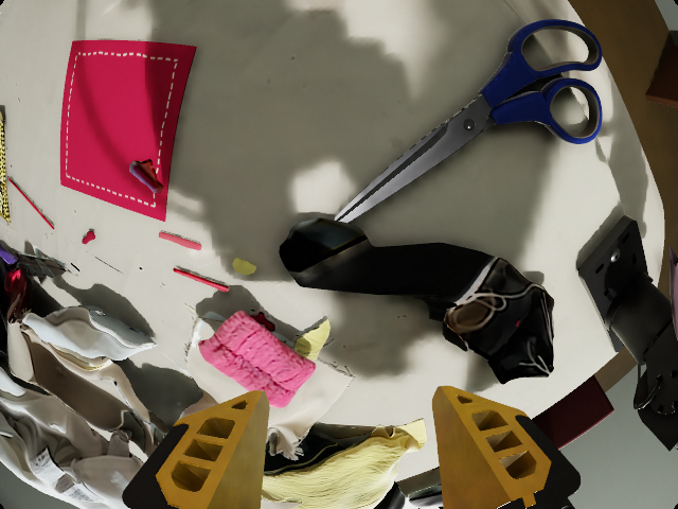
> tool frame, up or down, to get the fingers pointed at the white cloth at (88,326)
down
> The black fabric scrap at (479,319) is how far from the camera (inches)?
6.6 inches
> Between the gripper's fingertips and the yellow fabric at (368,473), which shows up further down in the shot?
the yellow fabric at (368,473)
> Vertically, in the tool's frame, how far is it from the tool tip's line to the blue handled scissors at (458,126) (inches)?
up 3.8 inches
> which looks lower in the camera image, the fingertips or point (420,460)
point (420,460)
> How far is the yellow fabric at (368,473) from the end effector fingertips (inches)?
10.0 inches
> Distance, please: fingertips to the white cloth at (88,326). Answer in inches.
9.1 inches
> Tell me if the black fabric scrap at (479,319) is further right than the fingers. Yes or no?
yes
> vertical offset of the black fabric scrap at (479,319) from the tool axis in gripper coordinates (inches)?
down 0.5 inches
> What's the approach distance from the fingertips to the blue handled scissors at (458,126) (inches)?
3.2 inches
